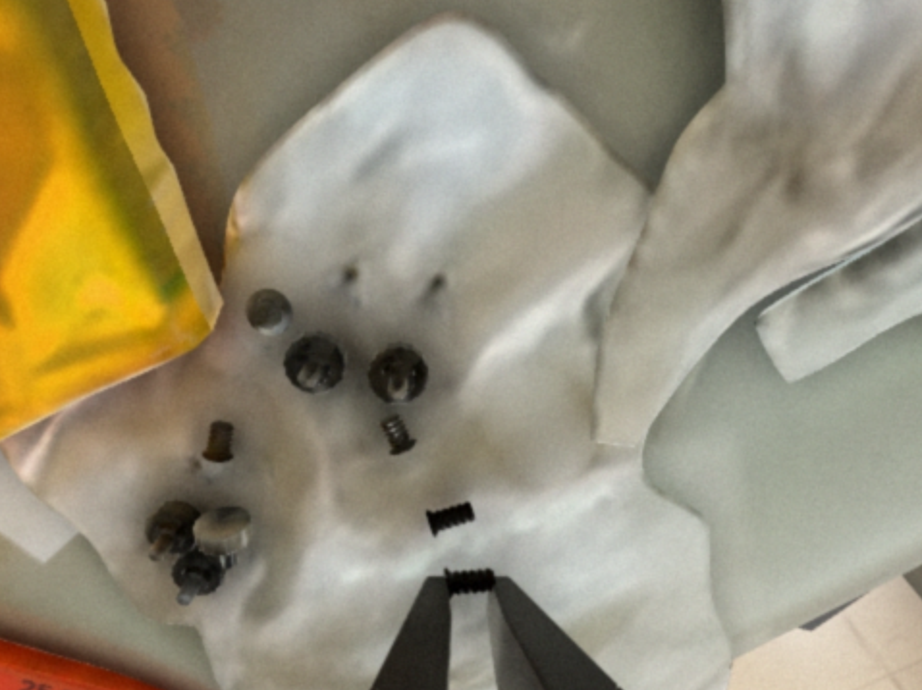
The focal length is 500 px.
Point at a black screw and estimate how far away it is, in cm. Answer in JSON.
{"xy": [488, 579], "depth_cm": 9.9}
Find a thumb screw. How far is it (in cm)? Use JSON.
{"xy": [317, 369], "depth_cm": 8.9}
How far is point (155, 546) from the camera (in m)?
0.10
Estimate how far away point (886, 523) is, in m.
0.12
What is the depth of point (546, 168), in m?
0.08
